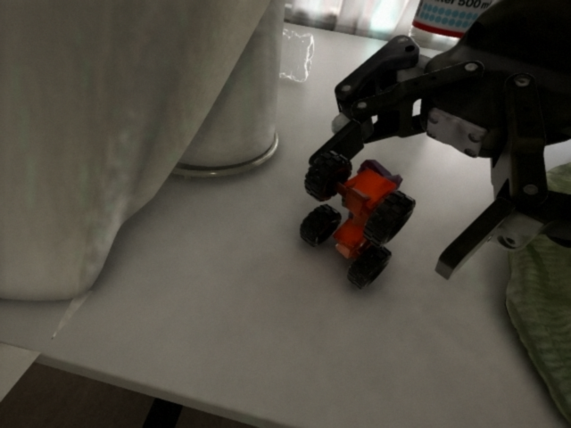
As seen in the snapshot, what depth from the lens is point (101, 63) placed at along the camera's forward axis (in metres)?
0.118

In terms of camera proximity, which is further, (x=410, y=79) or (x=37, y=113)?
(x=410, y=79)

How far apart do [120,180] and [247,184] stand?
0.105 m

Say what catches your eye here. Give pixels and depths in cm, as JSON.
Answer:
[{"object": "toy truck", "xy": [368, 209], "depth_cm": 14.6}, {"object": "paper towel holder", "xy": [243, 168], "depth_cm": 23.8}]

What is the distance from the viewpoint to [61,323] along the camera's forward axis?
14.1cm

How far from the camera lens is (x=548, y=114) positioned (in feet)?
0.442

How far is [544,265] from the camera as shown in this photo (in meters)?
0.186

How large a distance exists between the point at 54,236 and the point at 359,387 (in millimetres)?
157

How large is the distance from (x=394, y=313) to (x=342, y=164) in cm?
8.9

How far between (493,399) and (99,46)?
23.0 cm

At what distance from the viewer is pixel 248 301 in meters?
0.161

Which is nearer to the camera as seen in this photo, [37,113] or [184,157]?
[37,113]

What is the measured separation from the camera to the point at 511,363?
153 millimetres

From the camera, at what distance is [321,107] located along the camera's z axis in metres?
0.367

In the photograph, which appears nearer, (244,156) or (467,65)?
(467,65)

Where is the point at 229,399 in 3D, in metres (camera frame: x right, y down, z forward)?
(-0.024, 0.079, 0.126)

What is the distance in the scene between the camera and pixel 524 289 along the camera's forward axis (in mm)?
175

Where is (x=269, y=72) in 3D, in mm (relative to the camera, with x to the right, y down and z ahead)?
(-11, -102, 214)
